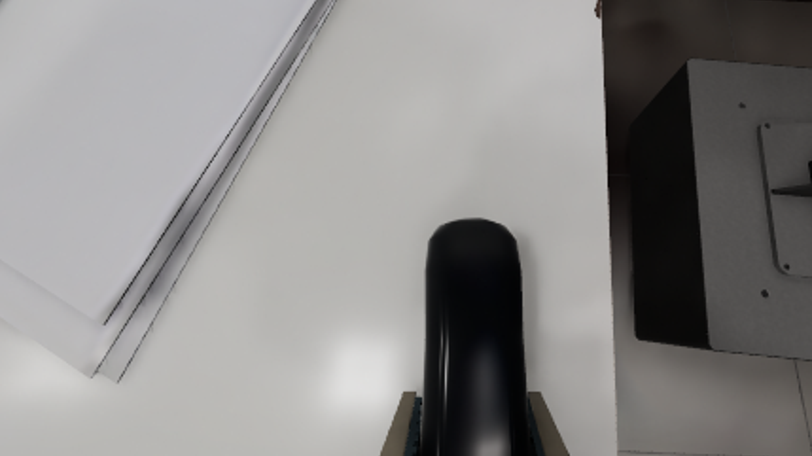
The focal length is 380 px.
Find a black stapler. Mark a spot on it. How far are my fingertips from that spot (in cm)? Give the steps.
Where the fingertips would meet: at (471, 424), depth ≈ 12.4 cm
Black stapler: at (489, 398), depth ≈ 9.6 cm
Ahead = object depth - fingertip depth = 9.6 - 12.4 = -2.8 cm
Right of the fingertips ≈ 0.4 cm
Down from the fingertips ≈ -2.2 cm
Total distance = sqrt(ahead^2 + right^2 + down^2) = sqrt((-2.8)^2 + 0.4^2 + (-2.2)^2) = 3.6 cm
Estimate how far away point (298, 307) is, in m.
0.171
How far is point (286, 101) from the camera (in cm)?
20.0
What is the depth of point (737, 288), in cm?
56.5
